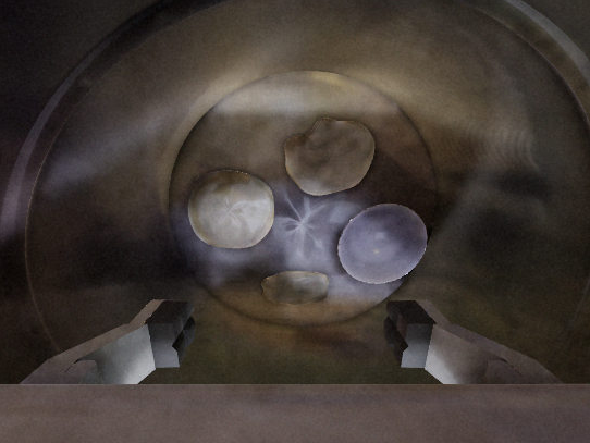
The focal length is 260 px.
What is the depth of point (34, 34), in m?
0.10
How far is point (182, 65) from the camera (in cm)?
20.5
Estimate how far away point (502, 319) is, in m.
0.31
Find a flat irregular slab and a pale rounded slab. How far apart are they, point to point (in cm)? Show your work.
Flat irregular slab: pixel (328, 149), depth ~ 39.2 cm
Pale rounded slab: pixel (244, 196), depth ~ 42.2 cm
Difference in the image plane ~ 14.9 cm
Depth difference = 42.2 - 39.2 = 3.0 cm
Total distance = sqrt(difference in the image plane**2 + depth difference**2) = sqrt(14.9**2 + 3.0**2) = 15.2 cm
